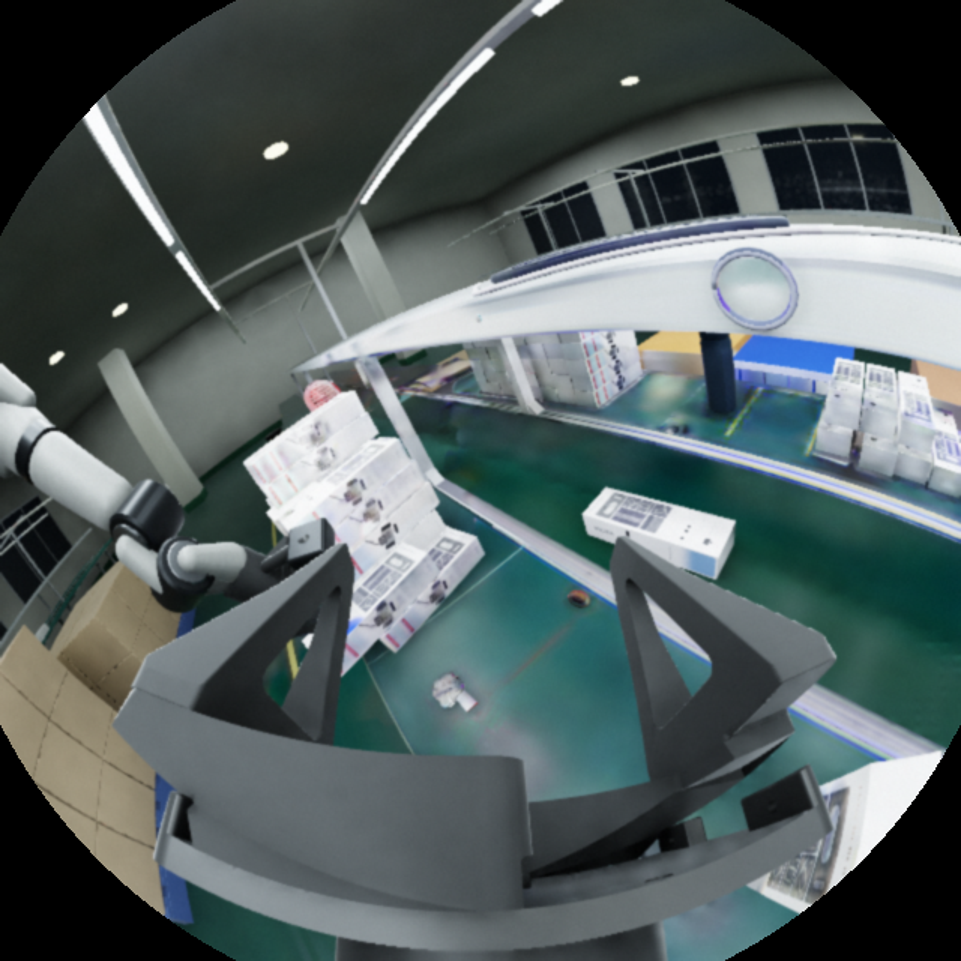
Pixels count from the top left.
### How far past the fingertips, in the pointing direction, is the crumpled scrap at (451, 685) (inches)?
Something like 4.5 inches.

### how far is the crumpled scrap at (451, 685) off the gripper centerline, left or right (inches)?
1.3 inches left, roughly.

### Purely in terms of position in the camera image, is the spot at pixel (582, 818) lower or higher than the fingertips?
In the camera image, the spot at pixel (582, 818) appears lower than the fingertips.

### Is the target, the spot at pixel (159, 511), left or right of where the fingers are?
left

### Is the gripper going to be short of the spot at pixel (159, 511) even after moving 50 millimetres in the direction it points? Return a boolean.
True

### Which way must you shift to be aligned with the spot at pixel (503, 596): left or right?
My answer: right.

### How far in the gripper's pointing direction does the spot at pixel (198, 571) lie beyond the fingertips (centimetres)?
8.5 centimetres from the fingertips.

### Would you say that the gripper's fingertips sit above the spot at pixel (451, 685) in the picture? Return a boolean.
True.

